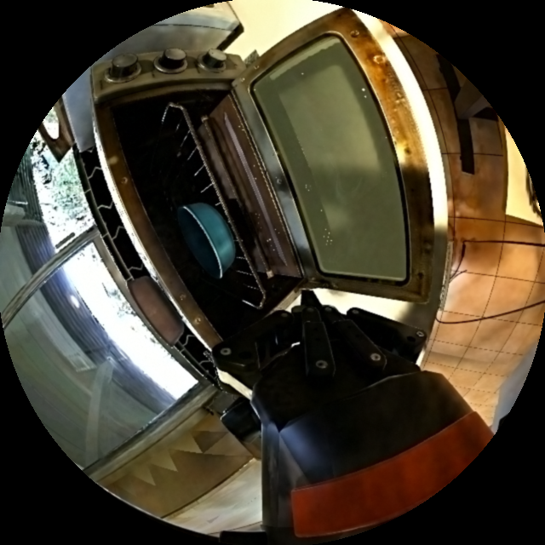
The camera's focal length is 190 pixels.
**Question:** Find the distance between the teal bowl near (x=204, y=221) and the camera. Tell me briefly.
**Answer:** Approximately 200 millimeters.

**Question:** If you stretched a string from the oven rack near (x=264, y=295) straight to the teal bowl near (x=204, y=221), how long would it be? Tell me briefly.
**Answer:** Around 130 millimeters, point to point.

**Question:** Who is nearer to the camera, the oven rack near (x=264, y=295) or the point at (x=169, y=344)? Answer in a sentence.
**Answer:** The point at (x=169, y=344) is in front.

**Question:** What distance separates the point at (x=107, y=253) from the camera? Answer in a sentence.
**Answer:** The point at (x=107, y=253) sits about 445 millimeters away.

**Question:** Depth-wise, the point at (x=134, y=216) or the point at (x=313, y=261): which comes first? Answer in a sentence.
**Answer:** The nearer one is the point at (x=134, y=216).

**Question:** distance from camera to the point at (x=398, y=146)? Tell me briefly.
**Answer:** Close to 116 millimeters.

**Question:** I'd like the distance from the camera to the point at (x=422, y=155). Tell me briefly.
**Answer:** 105 millimeters or so.

